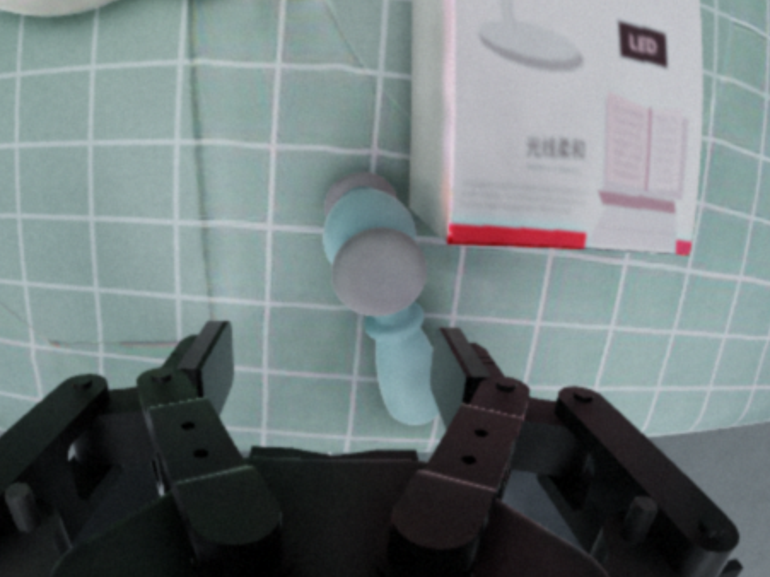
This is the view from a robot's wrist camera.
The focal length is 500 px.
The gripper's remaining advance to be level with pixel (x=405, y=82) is 93 mm.
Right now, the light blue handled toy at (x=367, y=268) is 32 mm from the gripper tips.
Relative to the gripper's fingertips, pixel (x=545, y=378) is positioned 119 mm right, 59 mm down and 93 mm forward.
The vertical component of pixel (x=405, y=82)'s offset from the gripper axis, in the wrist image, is 92 mm up.
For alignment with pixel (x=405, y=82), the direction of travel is right.
